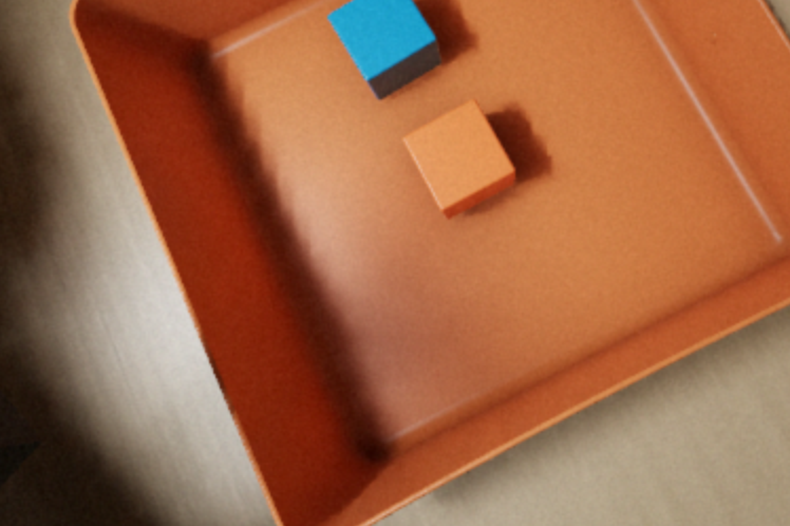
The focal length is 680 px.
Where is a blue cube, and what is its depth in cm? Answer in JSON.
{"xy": [385, 43], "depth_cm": 24.5}
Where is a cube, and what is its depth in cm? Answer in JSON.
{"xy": [478, 165], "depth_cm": 23.5}
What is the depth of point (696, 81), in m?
0.261
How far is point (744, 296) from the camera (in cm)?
21.5
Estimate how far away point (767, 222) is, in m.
0.253
